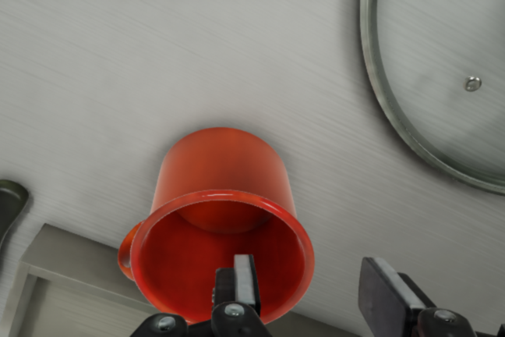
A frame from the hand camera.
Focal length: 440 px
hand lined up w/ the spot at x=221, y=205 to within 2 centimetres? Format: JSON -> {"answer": false}
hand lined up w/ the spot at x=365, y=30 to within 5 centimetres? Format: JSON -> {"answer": false}
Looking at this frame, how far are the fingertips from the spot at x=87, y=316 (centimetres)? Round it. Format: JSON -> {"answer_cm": 23}
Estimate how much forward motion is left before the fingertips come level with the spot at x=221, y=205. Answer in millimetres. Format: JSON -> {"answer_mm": 122}
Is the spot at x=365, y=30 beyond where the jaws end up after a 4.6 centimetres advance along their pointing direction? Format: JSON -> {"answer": true}
